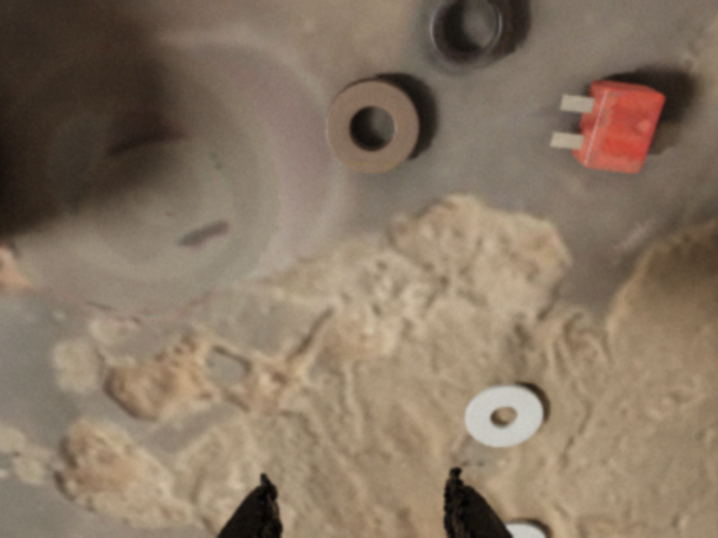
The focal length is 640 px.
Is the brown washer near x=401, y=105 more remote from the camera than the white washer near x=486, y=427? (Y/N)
N
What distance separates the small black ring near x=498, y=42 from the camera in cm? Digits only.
15.5
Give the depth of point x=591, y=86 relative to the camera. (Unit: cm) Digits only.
16.4
